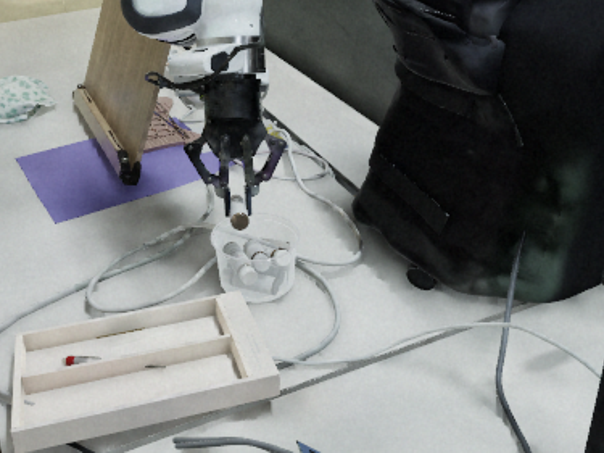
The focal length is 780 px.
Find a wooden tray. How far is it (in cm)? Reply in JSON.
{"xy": [211, 332], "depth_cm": 96.0}
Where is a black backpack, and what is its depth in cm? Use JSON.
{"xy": [566, 73], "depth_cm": 84.9}
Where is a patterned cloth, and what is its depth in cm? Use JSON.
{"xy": [18, 91], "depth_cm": 162.9}
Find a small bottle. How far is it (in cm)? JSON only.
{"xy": [240, 221], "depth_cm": 98.3}
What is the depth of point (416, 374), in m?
0.890
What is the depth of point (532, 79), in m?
0.865
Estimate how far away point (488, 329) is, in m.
0.953
